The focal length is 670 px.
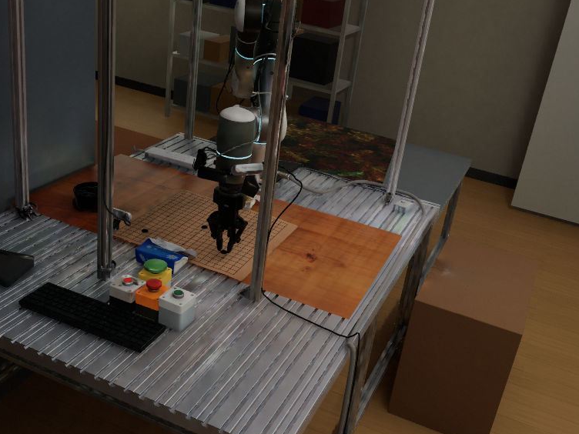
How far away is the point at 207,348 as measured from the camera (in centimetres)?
166.9

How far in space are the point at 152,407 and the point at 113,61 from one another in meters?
0.819

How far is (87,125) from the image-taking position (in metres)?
2.475

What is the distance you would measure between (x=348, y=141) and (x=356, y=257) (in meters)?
1.467

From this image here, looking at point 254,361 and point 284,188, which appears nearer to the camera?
point 254,361

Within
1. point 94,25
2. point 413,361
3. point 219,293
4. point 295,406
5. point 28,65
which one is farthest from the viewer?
point 413,361

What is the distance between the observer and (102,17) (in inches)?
62.21

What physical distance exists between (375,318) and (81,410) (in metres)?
1.165

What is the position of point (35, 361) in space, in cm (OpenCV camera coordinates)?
(-60.1, 34.1, 159.4)

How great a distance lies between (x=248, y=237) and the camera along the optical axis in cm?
219.8

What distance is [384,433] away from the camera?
254.2cm

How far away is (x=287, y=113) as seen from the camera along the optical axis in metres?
3.858

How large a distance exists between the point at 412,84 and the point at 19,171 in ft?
4.489

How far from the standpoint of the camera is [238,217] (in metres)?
1.991

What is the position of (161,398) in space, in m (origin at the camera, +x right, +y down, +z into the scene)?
(-0.285, 0.405, 1.499)

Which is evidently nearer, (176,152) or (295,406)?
(295,406)

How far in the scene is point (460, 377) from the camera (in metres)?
2.459
